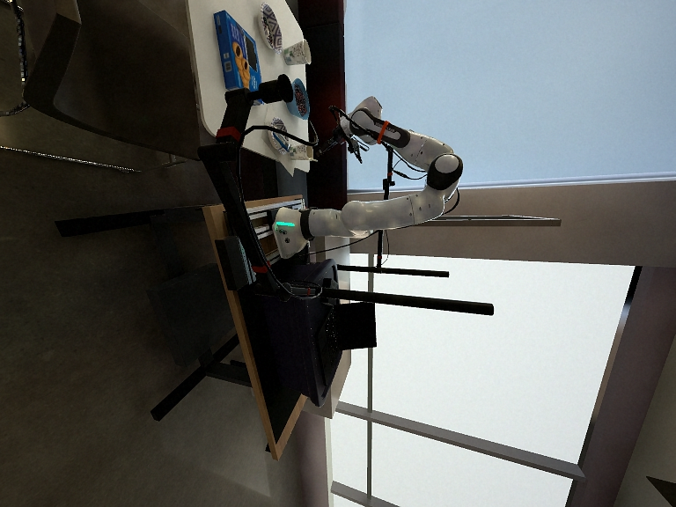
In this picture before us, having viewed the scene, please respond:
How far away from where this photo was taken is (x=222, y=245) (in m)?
0.629

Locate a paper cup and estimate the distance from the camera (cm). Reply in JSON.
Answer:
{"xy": [303, 55], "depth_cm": 97.6}

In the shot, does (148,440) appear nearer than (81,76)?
No

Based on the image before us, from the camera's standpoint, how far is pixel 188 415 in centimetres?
140.3

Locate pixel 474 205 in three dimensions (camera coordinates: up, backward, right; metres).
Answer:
(0.396, -1.698, 1.130)

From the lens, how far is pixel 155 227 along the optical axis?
43.85 inches

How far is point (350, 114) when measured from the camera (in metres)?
0.906

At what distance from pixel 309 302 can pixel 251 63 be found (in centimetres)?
89.8

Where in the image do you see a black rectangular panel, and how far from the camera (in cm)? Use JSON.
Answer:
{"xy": [352, 323], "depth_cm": 107.0}

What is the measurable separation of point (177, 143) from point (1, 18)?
637 mm

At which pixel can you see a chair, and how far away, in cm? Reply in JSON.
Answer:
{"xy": [102, 46], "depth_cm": 63.6}

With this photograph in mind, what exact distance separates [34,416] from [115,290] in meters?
0.509

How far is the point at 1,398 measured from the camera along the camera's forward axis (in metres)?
0.736

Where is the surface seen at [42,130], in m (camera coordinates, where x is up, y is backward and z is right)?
(0.476, -0.797, -1.144)

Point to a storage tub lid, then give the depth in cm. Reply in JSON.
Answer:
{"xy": [316, 312], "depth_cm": 87.1}

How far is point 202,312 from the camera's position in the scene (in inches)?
50.54

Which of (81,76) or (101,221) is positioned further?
(101,221)

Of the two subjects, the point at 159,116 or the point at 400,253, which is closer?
the point at 159,116

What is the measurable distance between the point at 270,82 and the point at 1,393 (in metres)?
1.409

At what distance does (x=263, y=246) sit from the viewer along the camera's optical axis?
85.9 centimetres

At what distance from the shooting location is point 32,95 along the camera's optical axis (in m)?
0.485
